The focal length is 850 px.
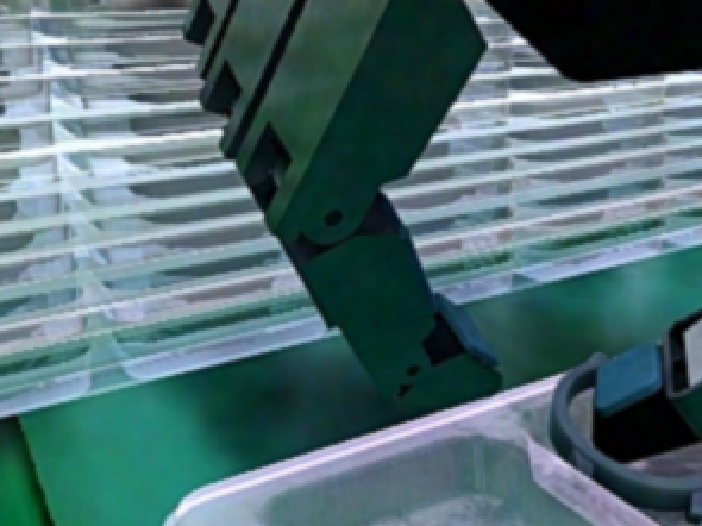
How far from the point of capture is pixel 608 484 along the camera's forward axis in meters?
0.204

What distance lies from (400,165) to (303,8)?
0.038m

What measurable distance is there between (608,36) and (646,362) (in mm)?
93

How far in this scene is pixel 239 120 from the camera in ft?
0.614

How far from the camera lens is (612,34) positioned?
0.157m

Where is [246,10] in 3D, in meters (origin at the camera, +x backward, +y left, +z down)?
(-0.193, 0.023, -0.056)

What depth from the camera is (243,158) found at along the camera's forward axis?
0.595 ft

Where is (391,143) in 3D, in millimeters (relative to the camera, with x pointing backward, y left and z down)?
(-164, -8, -23)

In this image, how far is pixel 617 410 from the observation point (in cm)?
21.1

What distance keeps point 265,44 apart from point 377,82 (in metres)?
0.039

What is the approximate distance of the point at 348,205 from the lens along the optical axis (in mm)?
169

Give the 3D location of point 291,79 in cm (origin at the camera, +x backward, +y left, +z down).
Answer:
(-16.9, 1.1, -3.6)

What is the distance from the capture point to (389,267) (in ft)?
0.607

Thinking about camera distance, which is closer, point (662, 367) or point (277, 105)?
point (277, 105)

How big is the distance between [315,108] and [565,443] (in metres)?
0.110

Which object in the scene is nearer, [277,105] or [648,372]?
[277,105]

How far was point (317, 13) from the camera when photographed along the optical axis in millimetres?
164

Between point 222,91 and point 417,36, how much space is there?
2.68 inches

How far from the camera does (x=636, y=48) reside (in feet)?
0.529
